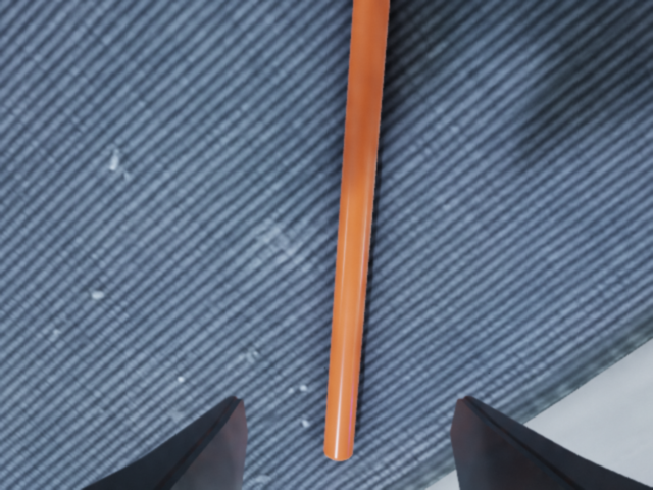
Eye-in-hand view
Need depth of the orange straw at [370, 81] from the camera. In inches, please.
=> About 5.5in
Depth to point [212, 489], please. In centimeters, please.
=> About 8.2cm
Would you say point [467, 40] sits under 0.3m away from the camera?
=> Yep
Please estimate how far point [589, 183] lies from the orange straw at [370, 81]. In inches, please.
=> About 2.5in
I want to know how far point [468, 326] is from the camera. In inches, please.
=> About 6.5in
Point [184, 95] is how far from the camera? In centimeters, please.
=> About 14.8cm
